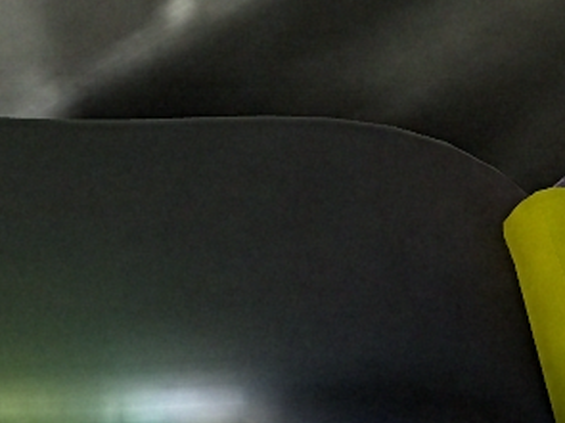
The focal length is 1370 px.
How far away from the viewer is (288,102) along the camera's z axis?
12.3 centimetres

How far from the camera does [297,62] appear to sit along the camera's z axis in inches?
4.74

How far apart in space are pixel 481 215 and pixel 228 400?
2.6 cm

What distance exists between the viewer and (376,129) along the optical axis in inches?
3.96

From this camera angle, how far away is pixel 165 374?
0.079 m

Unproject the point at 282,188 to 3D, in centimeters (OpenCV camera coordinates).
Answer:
(0.0, -0.2, 9.2)

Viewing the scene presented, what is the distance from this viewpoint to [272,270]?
0.280 ft

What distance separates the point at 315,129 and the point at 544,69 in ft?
0.104

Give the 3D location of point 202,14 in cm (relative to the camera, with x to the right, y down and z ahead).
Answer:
(-0.7, -1.7, 11.7)

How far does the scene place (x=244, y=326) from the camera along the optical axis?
0.268 ft

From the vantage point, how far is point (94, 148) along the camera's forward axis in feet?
0.316

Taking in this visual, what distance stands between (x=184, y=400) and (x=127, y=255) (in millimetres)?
13

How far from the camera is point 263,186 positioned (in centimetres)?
9.2

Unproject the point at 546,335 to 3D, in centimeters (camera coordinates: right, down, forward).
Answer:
(1.6, 0.8, 8.5)

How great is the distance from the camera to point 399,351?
8.1cm
